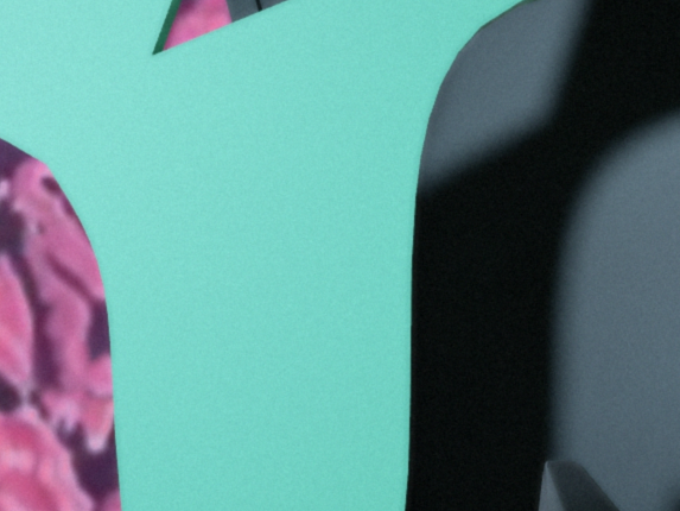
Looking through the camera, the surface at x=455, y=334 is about 22 cm away.
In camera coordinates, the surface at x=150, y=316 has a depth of 15 cm.
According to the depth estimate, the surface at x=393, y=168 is 15 cm from the camera.
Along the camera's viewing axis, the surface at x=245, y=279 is 15 cm out.
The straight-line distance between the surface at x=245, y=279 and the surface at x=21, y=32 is 3 cm.
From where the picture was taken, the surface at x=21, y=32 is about 15 cm away.
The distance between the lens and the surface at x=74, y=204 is 15 cm.
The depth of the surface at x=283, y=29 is 15 cm.
